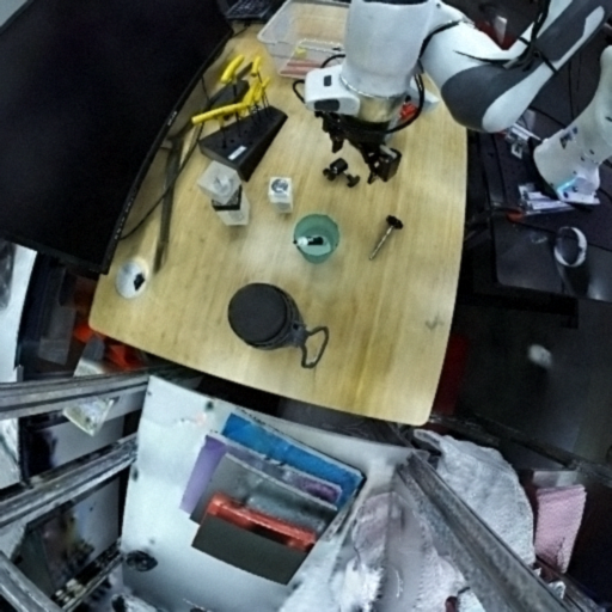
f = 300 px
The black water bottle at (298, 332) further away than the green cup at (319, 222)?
No
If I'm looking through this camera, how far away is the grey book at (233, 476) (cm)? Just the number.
44.2
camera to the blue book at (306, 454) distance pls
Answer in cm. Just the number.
49.0
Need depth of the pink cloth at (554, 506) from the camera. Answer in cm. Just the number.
44.3
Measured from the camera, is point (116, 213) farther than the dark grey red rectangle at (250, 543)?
Yes
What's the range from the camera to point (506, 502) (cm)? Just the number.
45.5
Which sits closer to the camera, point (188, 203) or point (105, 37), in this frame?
point (105, 37)
